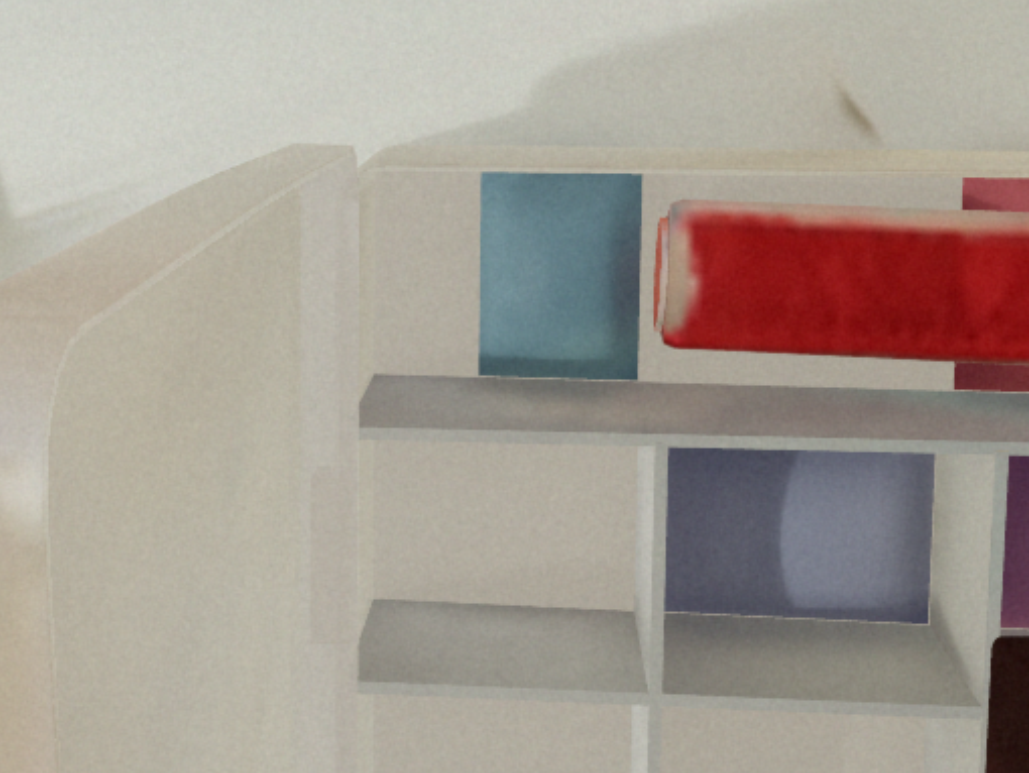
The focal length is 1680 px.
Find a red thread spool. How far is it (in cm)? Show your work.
Position in the image: (810, 263)
Endpoints: (857, 357), (863, 205)
Apparent size = √((863 − 857)² + (357 − 205)²) = 152 px
True size ≈ 2.0 cm
Depth = focal length × true size ÷ apparent size = 1680 × 2.0 ÷ 152 = 22.1 cm
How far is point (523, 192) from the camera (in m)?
0.227
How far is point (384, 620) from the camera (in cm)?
23.4
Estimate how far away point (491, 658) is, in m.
0.221
